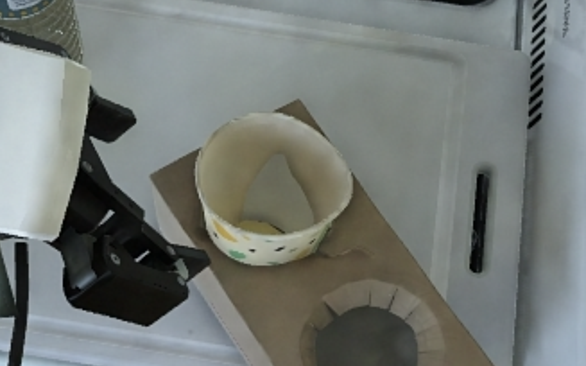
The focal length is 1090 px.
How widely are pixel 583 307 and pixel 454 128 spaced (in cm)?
18.1

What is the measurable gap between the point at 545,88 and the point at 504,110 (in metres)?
0.034

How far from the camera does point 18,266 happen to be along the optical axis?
1.355 feet

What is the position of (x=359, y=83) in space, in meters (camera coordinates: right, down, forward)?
(0.048, -0.072, 0.797)

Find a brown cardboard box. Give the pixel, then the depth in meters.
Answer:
(387,327), 0.708 meters

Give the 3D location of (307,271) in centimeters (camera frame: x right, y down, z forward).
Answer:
(0.8, 5.2, 64.0)

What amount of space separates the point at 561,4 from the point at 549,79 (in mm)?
60

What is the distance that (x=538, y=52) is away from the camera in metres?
0.823

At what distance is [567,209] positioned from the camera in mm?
712

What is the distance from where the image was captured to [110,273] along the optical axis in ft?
1.497

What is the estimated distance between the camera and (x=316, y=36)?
2.677 ft

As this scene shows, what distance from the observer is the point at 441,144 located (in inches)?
30.58

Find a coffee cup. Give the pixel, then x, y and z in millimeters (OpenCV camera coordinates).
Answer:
(332,183), at (24, 1, 655)

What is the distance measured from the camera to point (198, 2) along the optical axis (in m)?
0.821

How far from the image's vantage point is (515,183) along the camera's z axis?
2.511 feet
